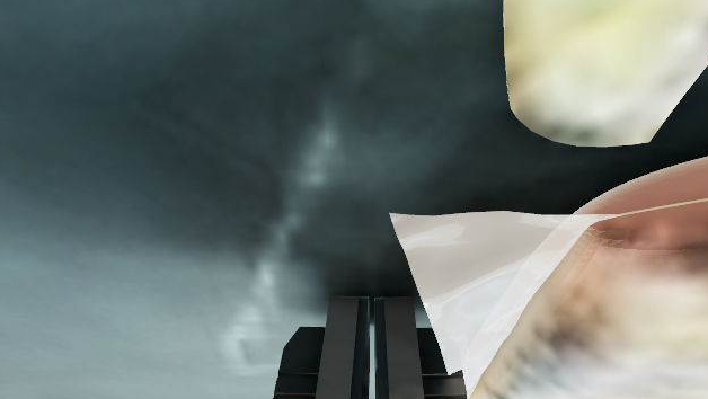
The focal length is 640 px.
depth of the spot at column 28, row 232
0.102 m.
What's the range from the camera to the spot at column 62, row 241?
0.104 m.
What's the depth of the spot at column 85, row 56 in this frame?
0.073 m.
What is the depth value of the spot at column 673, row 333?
0.076 m.
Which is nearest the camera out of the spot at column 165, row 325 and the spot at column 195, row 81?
The spot at column 195, row 81.
